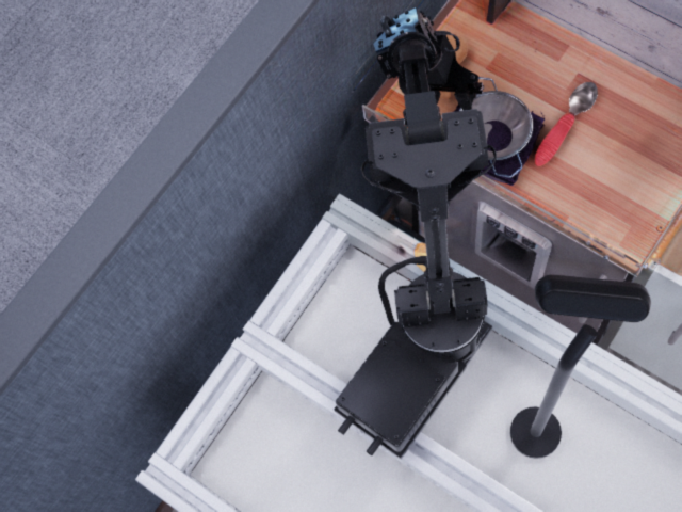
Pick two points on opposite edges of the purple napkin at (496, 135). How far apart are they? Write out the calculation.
Actual span ≈ 3.2 cm
Edge pixels: (487, 136), (512, 134)
Apparent span = √((512 - 487)² + (136 - 134)²) = 25 px
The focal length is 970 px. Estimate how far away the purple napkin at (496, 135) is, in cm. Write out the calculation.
Distance from the camera = focal length · actual span / apparent span = 970 · 3.2 / 25 = 124.2 cm
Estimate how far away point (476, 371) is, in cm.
120.0
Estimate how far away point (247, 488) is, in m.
1.182
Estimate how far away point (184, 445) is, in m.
1.169
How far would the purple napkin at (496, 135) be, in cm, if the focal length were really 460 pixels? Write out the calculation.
Distance from the camera = focal length · actual span / apparent span = 460 · 3.2 / 25 = 58.9 cm
